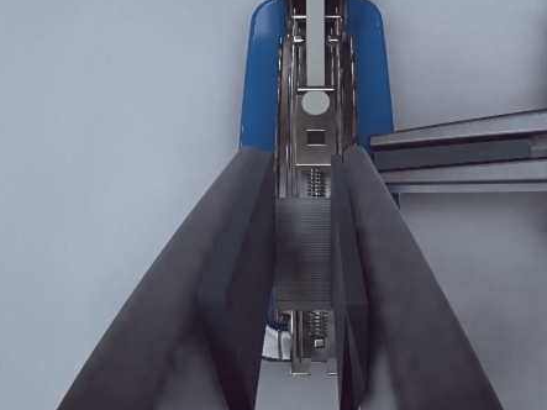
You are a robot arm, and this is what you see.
Query: Kindly provide the distance between the spot at pixel 290,236 and the spot at pixel 259,10. Measure in metres. Roughly is fine. Return JSON.
Result: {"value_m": 0.09}
Query: Kindly provide the distance between the spot at pixel 30,353 and the spot at pixel 466,242. Measure in metres. Roughly is fine. Return JSON.
Result: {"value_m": 0.19}
Query: Kindly provide the distance between the spot at pixel 442,132 and the spot at pixel 396,69. Measure in metres. Roughly is fine. Return JSON.
Result: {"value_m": 0.05}
Query: Taking 0.06 m as the threshold, is the spot at pixel 442,132 beyond it from the camera? Return JSON.
Result: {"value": true}
Query: Determine whether the spot at pixel 396,69 is positioned at a distance of less than 0.069 m from the camera. Return JSON.
Result: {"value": false}
